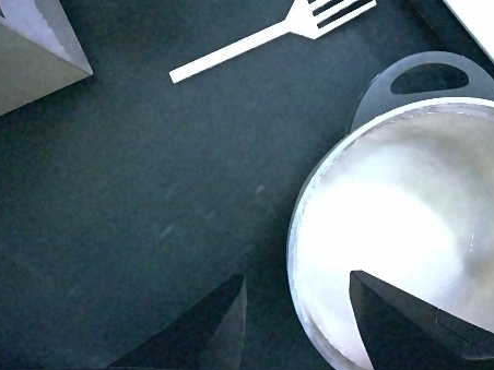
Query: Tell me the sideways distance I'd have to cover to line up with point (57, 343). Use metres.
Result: Roughly 0.132 metres to the left.
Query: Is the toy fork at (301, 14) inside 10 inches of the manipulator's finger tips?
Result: Yep
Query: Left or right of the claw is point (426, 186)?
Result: right
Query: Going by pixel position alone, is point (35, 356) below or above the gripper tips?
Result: In the 2D image, point (35, 356) is below the gripper tips.
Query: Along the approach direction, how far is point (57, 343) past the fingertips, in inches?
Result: About 2.2 inches, forward only.
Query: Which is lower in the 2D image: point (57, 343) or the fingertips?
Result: In the 2D image, point (57, 343) appears lower than the fingertips.
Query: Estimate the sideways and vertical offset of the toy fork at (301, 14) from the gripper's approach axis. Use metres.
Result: The gripper should go 0.006 metres to the right and 0.109 metres up.
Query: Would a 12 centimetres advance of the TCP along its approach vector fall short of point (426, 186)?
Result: Nope
